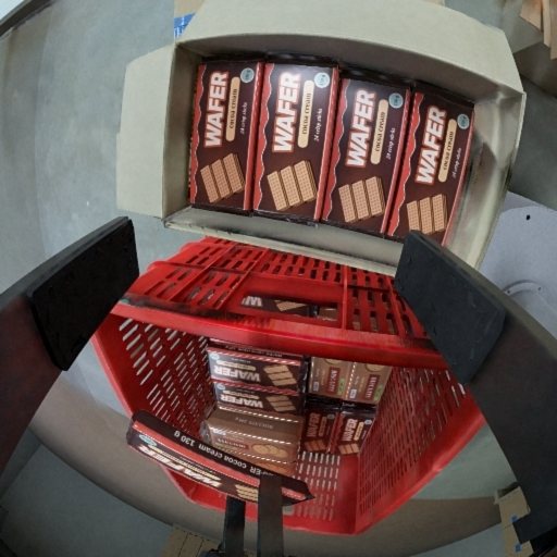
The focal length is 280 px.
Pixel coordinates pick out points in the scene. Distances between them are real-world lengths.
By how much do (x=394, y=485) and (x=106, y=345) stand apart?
466mm

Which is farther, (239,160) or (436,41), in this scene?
(239,160)

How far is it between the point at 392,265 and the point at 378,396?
15.29 inches

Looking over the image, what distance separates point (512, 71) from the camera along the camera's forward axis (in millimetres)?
151

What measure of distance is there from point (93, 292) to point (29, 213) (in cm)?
163.2

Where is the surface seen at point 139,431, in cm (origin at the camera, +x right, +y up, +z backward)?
(-12.8, -14.1, -20.6)

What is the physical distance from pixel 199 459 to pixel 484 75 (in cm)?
44.8

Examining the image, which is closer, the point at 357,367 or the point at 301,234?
the point at 301,234

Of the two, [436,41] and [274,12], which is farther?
[274,12]

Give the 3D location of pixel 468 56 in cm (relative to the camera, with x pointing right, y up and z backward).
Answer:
(18.3, 21.5, -16.0)

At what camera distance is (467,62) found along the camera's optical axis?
16.0 cm

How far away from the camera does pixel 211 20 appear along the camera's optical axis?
20.4cm

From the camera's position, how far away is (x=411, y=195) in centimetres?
30.3

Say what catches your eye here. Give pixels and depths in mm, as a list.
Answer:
- biscuit pack (268, 438): 511 mm
- wafer pack (452, 120): 248 mm
- red plastic crate (359, 491): 505 mm
- dark red snack box (223, 466): 217 mm

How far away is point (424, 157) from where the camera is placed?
0.912 feet

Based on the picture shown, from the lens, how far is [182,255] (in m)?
0.353

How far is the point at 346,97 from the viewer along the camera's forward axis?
27.3 cm

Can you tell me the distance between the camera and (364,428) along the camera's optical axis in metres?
0.559
